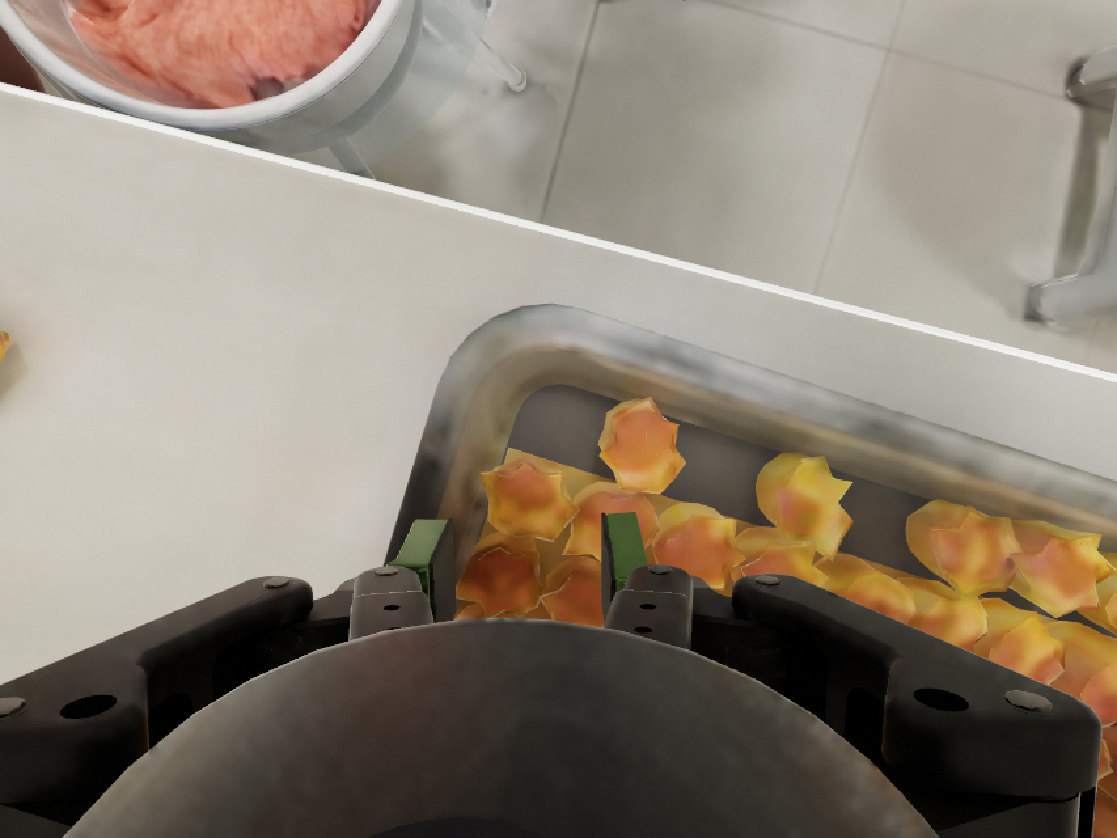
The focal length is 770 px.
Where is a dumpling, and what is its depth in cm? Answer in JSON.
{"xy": [955, 534], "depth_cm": 26.9}
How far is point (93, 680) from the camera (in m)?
0.10
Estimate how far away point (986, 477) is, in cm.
24.3
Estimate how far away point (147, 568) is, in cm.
30.5
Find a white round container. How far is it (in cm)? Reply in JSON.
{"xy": [33, 42], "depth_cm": 49.2}
